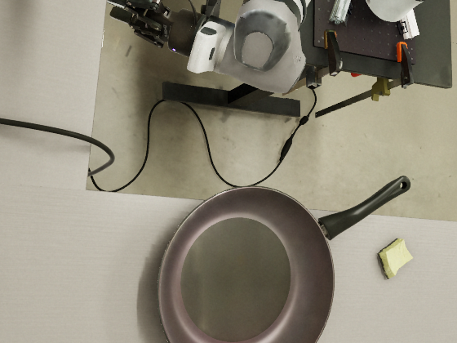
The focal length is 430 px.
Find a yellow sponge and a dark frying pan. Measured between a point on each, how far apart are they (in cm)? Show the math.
Yellow sponge: pixel (392, 264), depth ≈ 83.4 cm
Dark frying pan: pixel (252, 263), depth ≈ 73.6 cm
Offset across the image ≈ 28.2 cm
Depth offset = 83.4 - 73.6 = 9.8 cm
Straight-line distance = √(offset across the image² + depth offset²) = √(28.2² + 9.8²) = 29.9 cm
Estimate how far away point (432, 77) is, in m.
1.123
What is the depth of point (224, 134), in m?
1.764
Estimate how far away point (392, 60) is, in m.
1.069
